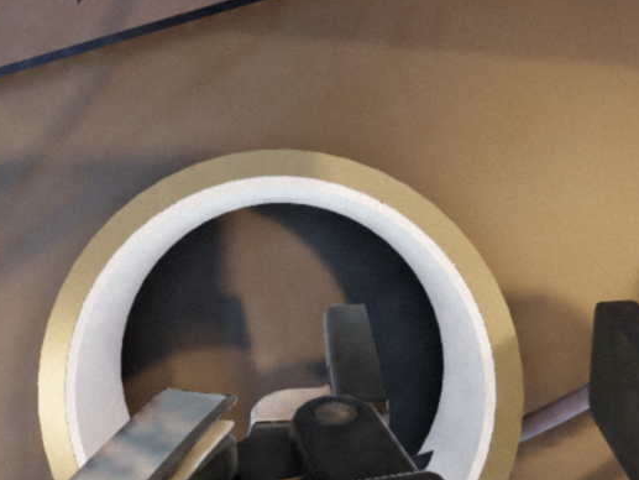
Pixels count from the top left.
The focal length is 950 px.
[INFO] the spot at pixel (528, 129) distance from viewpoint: 22.6cm
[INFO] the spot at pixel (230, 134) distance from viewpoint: 22.4cm
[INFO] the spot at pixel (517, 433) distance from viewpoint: 17.6cm
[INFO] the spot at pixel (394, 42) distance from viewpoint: 22.6cm
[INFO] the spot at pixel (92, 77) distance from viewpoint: 22.3cm
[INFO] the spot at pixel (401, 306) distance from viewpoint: 22.4cm
